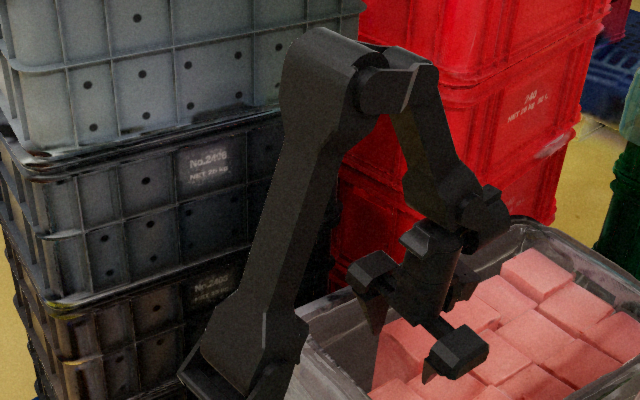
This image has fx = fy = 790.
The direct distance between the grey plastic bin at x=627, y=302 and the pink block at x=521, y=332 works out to 175 millimeters.
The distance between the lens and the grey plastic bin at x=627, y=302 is 1225 millimeters.
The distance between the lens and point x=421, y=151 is 730 millimeters.
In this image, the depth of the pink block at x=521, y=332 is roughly 1208 millimeters.
